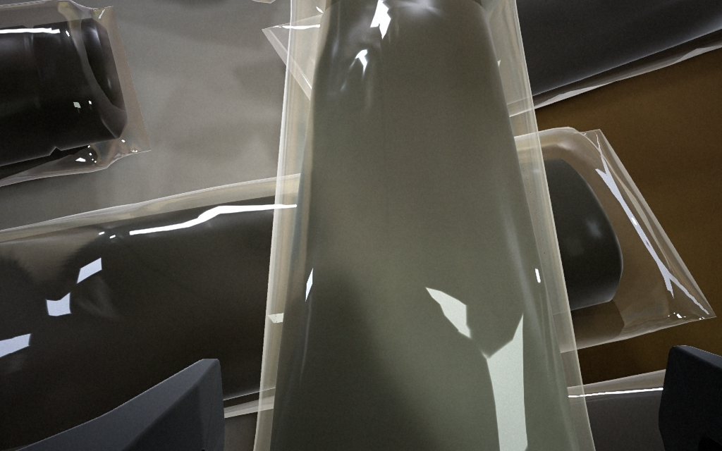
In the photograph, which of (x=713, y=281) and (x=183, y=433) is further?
(x=713, y=281)

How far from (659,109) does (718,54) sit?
3.8 cm

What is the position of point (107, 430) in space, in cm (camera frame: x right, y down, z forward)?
(-2.6, 2.1, 9.0)

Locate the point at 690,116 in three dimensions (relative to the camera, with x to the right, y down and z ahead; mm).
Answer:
(93, -31, 243)

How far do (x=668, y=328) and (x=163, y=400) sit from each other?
13.0cm

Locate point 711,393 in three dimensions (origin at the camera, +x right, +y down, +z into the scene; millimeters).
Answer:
(45, 22, 111)

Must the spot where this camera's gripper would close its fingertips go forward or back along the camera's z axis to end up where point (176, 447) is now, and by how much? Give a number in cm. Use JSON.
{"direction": "back", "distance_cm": 2.9}

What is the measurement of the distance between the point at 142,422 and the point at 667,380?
7.7 centimetres

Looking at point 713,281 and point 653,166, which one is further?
point 653,166

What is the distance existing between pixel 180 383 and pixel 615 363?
0.357 feet

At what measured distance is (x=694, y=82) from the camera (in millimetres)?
254

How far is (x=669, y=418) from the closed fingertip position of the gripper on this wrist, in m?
0.03

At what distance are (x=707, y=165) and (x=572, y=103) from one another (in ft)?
0.13

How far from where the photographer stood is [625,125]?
238 mm

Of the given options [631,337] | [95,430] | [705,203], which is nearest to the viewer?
[95,430]

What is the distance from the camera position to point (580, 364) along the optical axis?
185 millimetres

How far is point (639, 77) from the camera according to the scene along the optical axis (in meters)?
0.25

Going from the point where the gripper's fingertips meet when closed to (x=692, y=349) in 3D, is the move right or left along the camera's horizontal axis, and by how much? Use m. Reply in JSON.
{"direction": "right", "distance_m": 0.035}

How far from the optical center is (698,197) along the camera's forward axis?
22.2 cm

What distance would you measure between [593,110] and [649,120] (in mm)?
16

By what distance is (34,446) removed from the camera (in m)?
0.08

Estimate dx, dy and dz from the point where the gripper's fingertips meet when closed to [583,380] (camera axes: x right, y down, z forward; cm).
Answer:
(3.5, 0.8, 5.2)

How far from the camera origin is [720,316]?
197mm

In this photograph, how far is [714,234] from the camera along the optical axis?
8.42 inches

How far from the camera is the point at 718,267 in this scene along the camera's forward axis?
0.21 metres

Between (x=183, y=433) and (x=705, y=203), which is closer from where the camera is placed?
(x=183, y=433)

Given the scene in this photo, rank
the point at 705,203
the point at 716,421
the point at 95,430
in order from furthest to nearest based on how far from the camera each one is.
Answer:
the point at 705,203 → the point at 716,421 → the point at 95,430
